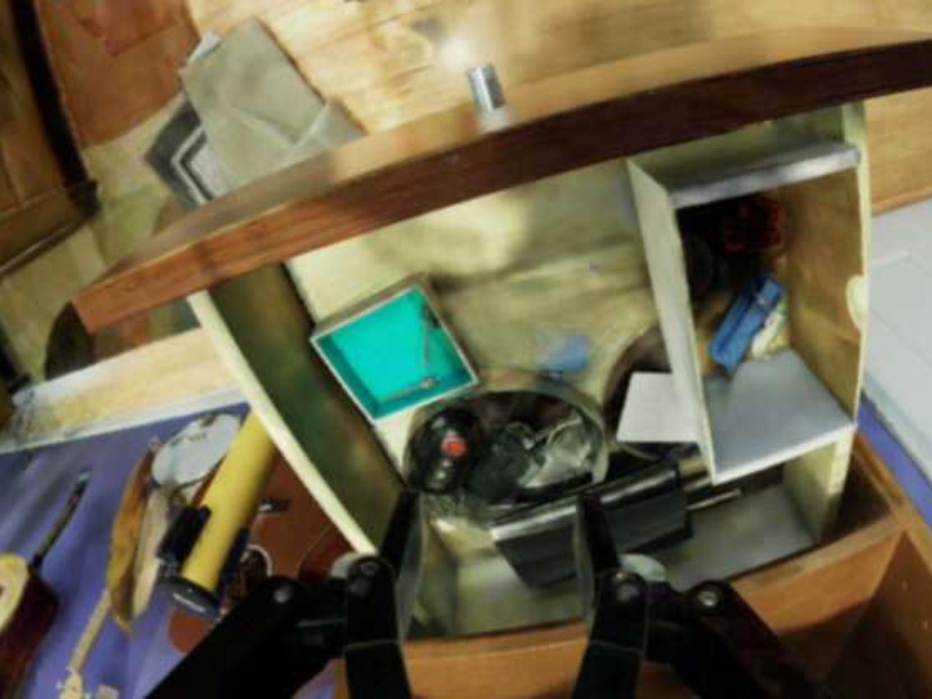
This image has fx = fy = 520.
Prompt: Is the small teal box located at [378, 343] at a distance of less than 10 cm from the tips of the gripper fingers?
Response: No

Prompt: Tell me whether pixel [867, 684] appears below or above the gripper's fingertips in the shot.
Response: Below

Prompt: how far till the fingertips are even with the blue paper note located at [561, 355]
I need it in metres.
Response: Around 0.150 m

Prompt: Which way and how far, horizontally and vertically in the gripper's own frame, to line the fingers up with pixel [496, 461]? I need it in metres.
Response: 0.005 m left, then 0.074 m down

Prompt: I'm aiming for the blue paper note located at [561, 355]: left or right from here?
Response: Right

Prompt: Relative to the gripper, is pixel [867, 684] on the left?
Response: No

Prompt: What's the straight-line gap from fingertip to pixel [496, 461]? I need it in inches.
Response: Around 6.3 in

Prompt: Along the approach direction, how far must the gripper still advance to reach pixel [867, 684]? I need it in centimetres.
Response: Around 3.9 cm

